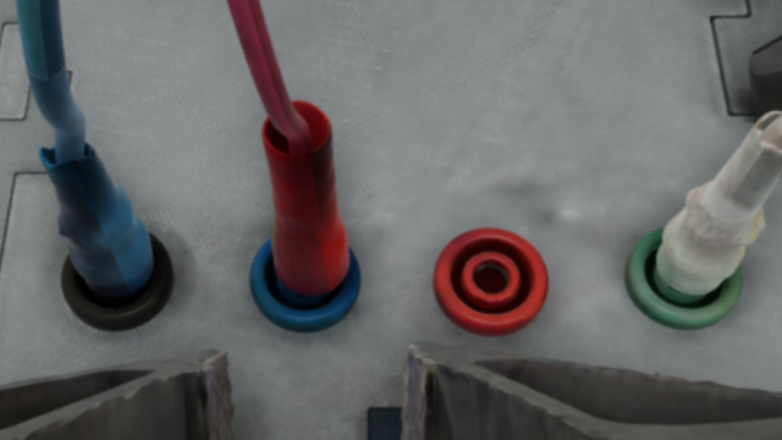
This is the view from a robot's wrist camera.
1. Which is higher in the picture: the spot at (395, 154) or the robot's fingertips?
The spot at (395, 154)
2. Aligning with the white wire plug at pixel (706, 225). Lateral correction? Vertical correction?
4.1 centimeters to the right, 1.8 centimeters up
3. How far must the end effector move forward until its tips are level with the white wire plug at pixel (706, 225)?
0.7 centimeters
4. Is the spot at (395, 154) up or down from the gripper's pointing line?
Up
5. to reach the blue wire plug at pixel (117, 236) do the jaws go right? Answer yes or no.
No
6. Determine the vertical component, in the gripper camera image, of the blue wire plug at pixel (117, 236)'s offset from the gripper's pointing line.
1.6 centimeters up
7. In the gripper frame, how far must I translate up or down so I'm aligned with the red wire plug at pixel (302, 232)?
1.7 centimeters up
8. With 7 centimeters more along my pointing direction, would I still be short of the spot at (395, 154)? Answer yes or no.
No
